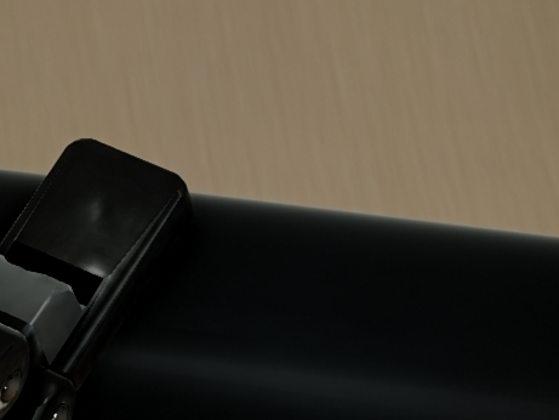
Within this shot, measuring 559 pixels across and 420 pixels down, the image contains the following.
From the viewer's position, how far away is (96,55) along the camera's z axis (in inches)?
56.94

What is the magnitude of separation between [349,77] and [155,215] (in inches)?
38.58

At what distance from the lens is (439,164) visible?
4.608 feet

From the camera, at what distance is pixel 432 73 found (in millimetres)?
1436

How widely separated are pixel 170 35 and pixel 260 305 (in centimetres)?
99.9

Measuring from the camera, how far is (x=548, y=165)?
1.403m

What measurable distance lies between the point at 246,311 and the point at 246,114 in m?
0.966

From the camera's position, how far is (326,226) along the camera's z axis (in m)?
0.469

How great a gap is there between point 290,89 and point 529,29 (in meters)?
0.118

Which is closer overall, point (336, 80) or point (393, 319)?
point (393, 319)

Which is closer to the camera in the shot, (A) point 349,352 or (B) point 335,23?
(A) point 349,352

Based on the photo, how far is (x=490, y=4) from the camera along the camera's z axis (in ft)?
4.788

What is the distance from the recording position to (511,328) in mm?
455

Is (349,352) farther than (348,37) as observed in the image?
No

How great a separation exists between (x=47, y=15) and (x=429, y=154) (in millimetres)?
200

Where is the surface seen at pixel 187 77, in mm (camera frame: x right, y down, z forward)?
(-43, -63, 1437)

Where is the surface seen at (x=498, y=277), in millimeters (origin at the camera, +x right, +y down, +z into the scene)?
(33, 10, 460)

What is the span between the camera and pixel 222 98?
142.9 cm

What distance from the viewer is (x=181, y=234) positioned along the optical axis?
0.465 metres

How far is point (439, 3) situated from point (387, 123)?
0.251 feet

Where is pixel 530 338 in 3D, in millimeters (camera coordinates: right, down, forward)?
(37, 19, 455)
